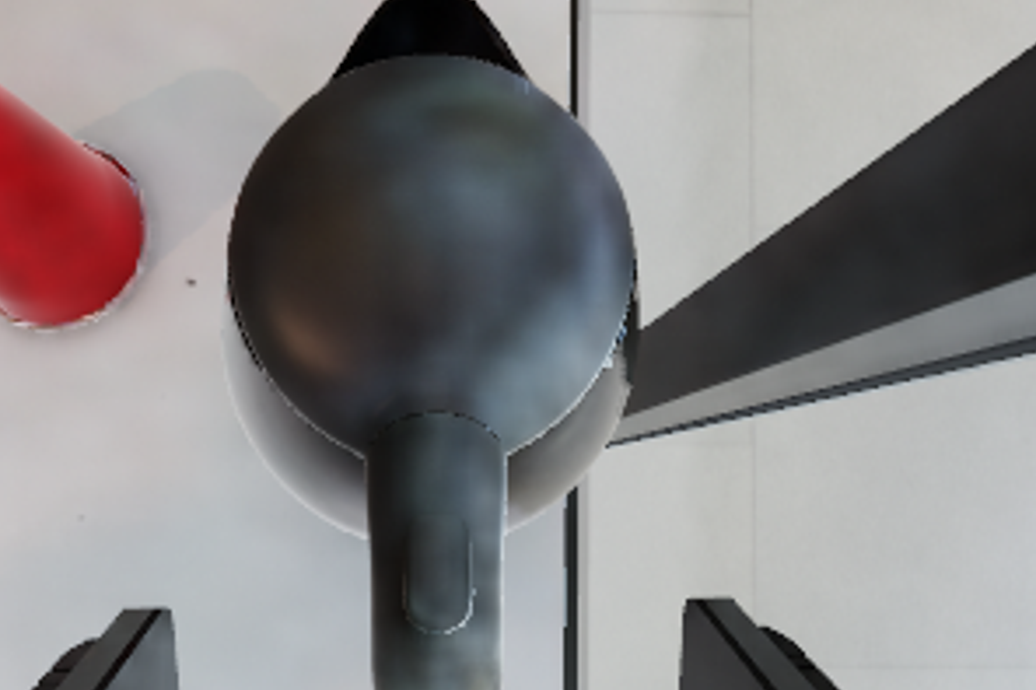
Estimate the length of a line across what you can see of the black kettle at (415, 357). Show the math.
Actual size ≈ 12.9 cm
Opposite edges: (224, 276), (608, 440)
Apparent size = sqrt((608 - 224)^2 + (440 - 276)^2) = 418 px
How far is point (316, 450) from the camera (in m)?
0.253
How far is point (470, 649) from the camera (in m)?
0.227
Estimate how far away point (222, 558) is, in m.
0.435
